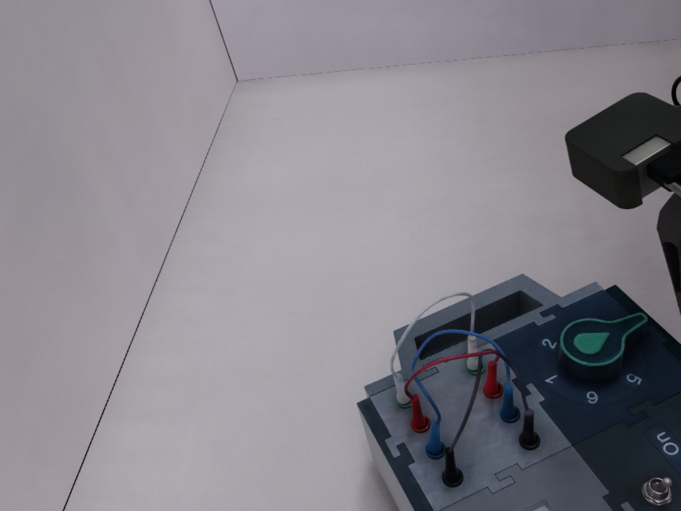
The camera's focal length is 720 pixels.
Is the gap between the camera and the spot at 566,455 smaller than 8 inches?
Nope.
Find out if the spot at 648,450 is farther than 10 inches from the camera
Yep.
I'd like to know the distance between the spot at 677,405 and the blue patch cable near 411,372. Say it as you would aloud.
Seven inches.
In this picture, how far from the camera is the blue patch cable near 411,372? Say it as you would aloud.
Eighteen inches.
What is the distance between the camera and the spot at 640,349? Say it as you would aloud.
Twenty inches.
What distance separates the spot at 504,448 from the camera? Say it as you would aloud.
Nineteen inches.
